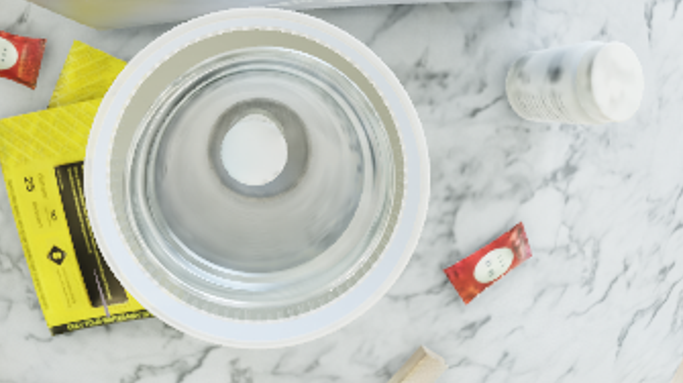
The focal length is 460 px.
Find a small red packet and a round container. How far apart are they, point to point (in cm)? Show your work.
Small red packet: pixel (482, 267), depth ≈ 30.9 cm
Round container: pixel (314, 223), depth ≈ 21.7 cm
Offset across the image ≈ 13.8 cm
Depth offset = 30.9 − 21.7 = 9.2 cm
Straight-line distance = √(offset across the image² + depth offset²) = √(13.8² + 9.2²) = 16.6 cm
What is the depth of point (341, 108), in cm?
18.2
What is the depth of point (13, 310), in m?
0.29
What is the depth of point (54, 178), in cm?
27.0
